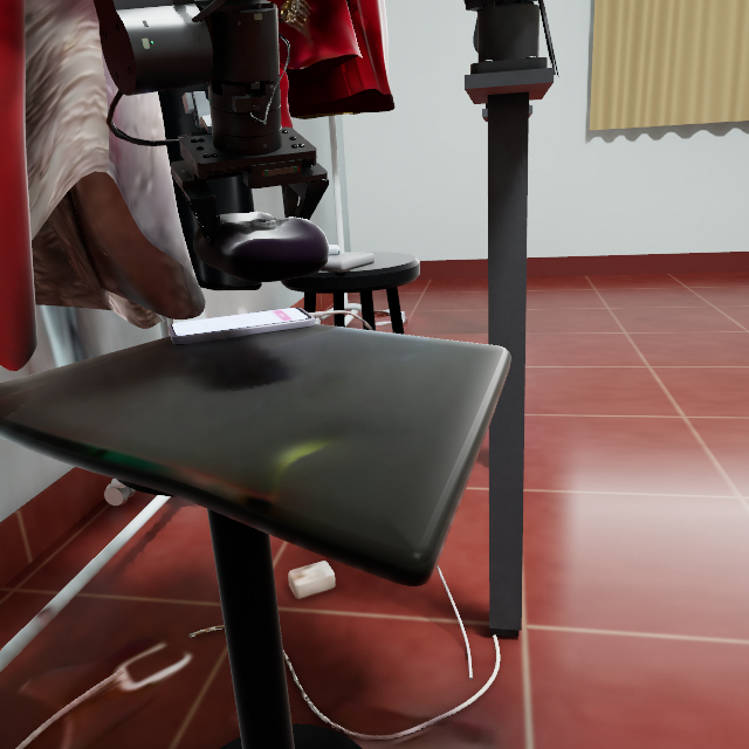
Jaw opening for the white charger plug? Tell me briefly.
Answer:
4.5 centimetres, roughly.
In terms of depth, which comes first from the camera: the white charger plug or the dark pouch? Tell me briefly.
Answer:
The dark pouch.
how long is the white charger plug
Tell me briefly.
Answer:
About 6.8 centimetres.
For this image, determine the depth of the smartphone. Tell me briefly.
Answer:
The depth is 75.0 centimetres.
